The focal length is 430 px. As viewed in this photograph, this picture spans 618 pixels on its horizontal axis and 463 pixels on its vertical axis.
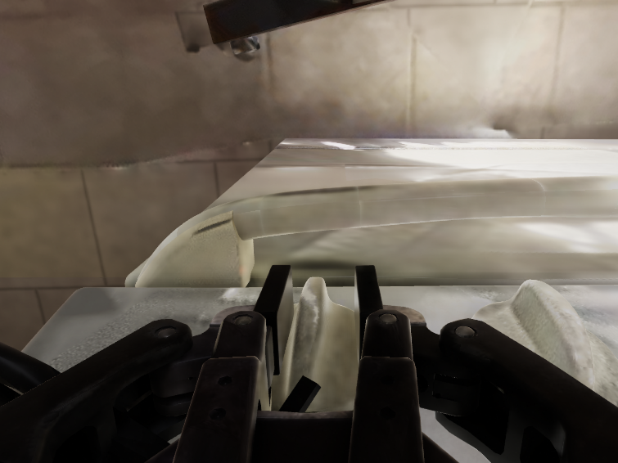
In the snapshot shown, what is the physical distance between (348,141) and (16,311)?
952mm

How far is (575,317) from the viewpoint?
0.464 feet

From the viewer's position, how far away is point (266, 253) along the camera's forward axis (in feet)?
0.867

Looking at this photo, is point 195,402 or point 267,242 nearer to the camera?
point 195,402

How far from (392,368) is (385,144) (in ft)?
2.463

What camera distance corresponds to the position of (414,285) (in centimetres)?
22.8

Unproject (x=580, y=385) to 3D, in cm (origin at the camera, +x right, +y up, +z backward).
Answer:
(5.5, -3.1, -8.4)

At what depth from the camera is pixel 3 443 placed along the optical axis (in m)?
0.079

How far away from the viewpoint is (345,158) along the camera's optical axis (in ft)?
2.125

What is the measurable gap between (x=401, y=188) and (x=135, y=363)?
151 mm

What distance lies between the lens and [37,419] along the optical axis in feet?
0.275

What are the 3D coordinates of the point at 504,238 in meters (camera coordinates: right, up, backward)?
(0.132, -0.005, -0.282)

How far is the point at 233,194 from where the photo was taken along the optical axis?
424 mm

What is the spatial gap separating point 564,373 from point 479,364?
0.017 metres

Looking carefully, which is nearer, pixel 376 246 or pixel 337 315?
pixel 337 315

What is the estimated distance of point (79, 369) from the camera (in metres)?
0.098

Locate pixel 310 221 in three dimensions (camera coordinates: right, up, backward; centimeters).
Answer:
(0.1, 0.5, -21.2)

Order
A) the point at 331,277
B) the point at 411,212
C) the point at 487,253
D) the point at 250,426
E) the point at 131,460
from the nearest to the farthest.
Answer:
the point at 250,426
the point at 131,460
the point at 411,212
the point at 331,277
the point at 487,253

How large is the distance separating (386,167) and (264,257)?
347 mm

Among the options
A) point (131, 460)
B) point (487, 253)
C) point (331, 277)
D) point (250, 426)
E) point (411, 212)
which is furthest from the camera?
point (487, 253)

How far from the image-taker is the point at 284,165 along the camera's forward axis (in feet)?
1.923

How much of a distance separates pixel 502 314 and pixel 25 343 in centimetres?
132.8

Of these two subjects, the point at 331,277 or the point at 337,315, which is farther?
the point at 331,277
